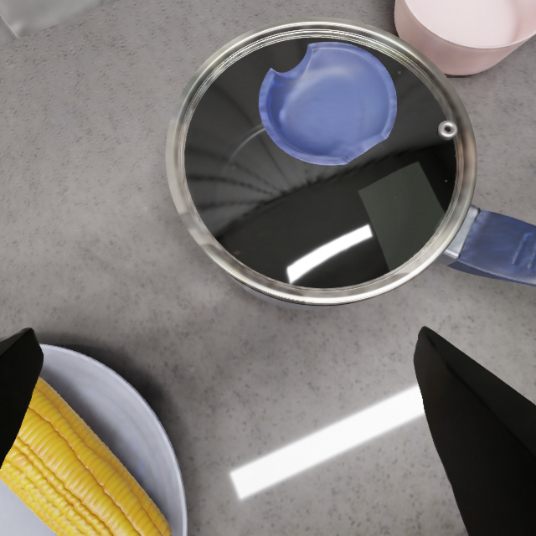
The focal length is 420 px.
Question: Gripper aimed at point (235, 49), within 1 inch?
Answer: no

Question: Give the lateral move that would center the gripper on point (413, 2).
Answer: 5 inches to the right

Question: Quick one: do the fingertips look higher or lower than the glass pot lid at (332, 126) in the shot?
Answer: lower

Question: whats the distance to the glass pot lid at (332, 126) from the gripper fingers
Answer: 5 inches

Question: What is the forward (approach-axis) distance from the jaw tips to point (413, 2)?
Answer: 13 inches

